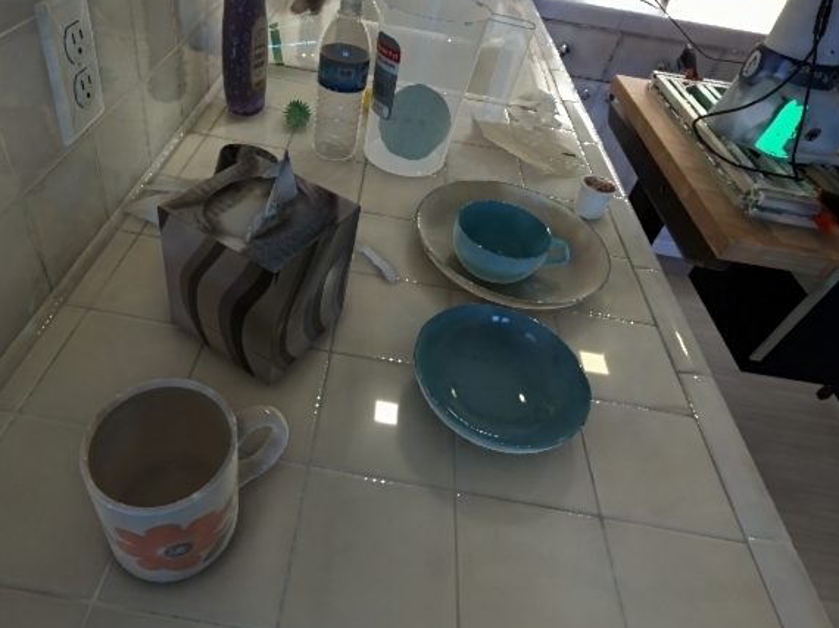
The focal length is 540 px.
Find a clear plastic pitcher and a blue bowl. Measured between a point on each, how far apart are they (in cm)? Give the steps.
Clear plastic pitcher: at (420, 88), depth: about 64.8 cm
Blue bowl: at (487, 352), depth: about 49.8 cm
Difference across the image: about 29.5 cm
Depth difference = 64.8 - 49.8 = 15.0 cm
Total distance = sqrt(difference across the image^2 + depth difference^2) = sqrt(29.5^2 + 15.0^2) = 33.1 cm
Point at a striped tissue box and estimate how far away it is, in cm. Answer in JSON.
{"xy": [293, 255], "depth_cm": 38.5}
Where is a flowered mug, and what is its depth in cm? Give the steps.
Position in the image: (139, 480)
Edges: (114, 556), (214, 389)
Size in the image = sqrt((214 - 114)^2 + (556 - 389)^2) = 195 px
Real size: about 11.3 cm
Depth = focal length * real size / size in the image = 540 * 11.3 / 195 = 31.3 cm
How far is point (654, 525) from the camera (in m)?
0.409
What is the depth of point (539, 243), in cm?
59.1
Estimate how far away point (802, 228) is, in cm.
79.9
